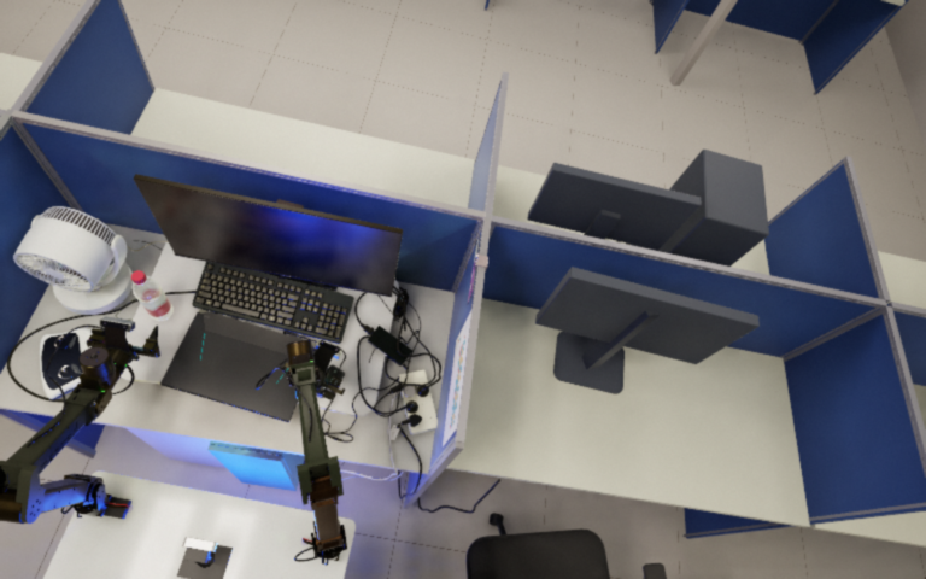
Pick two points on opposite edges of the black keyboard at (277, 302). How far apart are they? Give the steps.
Physical size: about 44.8 cm
Opposite edges: (199, 282), (348, 320)
Size in the image = sqrt((348 - 199)^2 + (320 - 282)^2) = 154 px
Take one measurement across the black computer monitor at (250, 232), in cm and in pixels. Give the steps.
Physical size: about 61.2 cm
Opposite edges: (150, 210), (396, 265)
Size in the image = sqrt((396 - 150)^2 + (265 - 210)^2) = 252 px
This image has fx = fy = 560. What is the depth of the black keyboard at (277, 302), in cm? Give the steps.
Depth = focal length * physical size / size in the image = 560 * 44.8 / 154 = 162.9 cm
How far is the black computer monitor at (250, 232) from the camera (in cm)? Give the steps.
Depth = focal length * physical size / size in the image = 560 * 61.2 / 252 = 136.0 cm
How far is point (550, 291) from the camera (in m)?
1.82
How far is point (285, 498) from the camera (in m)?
2.20
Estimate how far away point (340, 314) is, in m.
1.69
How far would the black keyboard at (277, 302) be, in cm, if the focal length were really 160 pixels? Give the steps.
Depth = focal length * physical size / size in the image = 160 * 44.8 / 154 = 46.5 cm
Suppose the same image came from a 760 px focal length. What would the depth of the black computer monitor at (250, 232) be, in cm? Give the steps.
Depth = focal length * physical size / size in the image = 760 * 61.2 / 252 = 184.6 cm
